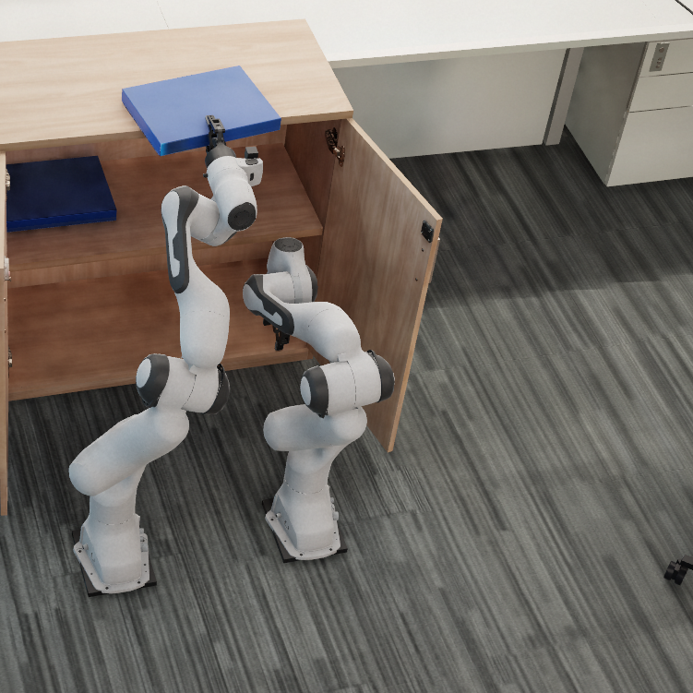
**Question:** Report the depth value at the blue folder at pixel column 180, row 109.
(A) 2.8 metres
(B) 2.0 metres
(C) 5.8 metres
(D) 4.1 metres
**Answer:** D

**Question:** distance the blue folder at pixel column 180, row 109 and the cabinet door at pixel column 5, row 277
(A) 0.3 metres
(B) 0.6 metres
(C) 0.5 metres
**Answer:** B

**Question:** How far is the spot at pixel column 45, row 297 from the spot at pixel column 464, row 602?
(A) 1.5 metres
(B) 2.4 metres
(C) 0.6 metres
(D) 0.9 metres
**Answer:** A

